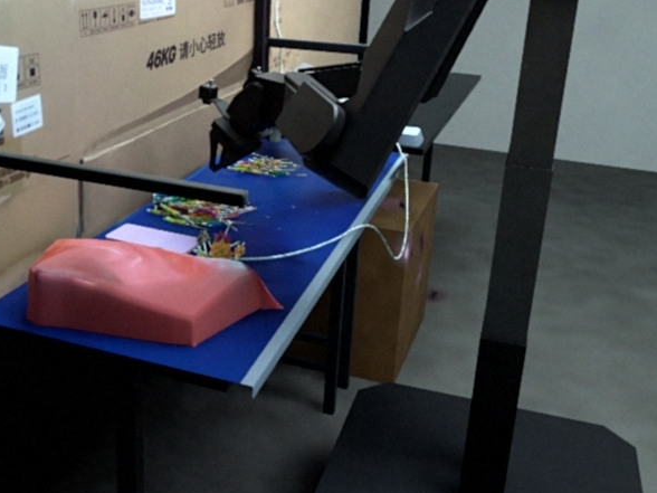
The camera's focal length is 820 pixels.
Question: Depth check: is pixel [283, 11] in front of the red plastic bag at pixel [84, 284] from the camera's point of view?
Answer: nope

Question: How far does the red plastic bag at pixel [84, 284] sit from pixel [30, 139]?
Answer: 0.26 m

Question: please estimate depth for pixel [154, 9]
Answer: 1.47 m

